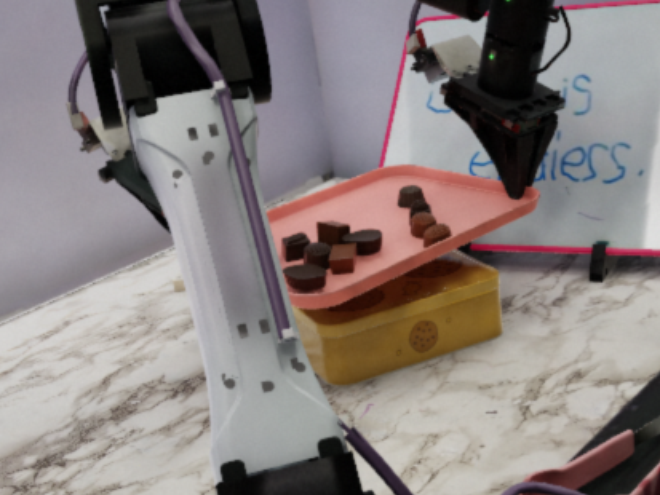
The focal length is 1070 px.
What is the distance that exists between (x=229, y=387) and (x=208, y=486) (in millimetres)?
345

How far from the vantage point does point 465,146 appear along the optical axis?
1224 mm

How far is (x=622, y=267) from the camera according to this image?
111.9 centimetres

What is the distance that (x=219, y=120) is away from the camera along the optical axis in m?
0.541

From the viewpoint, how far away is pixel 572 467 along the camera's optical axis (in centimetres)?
71.7

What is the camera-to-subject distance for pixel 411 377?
37.16 inches

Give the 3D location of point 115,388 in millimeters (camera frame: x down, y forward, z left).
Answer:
(134, 1011, 202)

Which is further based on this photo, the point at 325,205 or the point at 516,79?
the point at 325,205

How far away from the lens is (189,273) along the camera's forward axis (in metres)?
0.517

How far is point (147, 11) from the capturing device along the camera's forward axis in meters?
0.558

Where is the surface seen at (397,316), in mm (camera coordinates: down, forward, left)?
(62, 945, -60)

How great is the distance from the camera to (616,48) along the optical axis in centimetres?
117.6

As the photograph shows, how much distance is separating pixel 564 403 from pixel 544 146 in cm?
28.4

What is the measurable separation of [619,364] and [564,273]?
0.746 ft

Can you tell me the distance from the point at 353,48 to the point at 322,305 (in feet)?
2.531

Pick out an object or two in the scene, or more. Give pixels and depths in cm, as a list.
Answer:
- gold chocolate box (361,356): 94.0 cm
